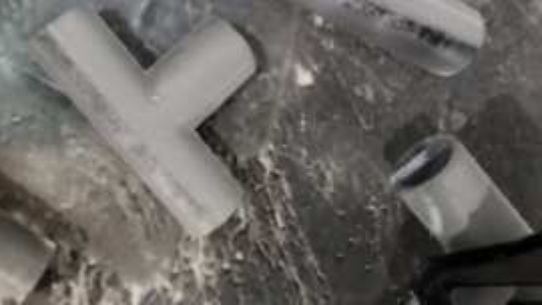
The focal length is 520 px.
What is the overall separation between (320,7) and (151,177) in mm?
91

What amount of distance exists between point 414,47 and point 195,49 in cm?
9.5

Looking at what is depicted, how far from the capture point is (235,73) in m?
0.179

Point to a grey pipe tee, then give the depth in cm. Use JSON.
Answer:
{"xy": [472, 209], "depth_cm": 16.9}

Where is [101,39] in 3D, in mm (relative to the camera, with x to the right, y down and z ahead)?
(-55, -37, 160)

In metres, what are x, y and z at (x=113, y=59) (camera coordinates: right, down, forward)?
(-0.051, -0.030, 0.161)

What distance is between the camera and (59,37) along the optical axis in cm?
15.4

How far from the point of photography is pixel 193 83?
17.0cm

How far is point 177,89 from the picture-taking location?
6.62 inches

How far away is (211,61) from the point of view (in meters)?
0.173

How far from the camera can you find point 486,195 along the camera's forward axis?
171 mm

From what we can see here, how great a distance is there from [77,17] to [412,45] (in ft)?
0.432

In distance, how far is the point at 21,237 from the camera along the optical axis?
6.15 inches

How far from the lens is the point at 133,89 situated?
0.164 m
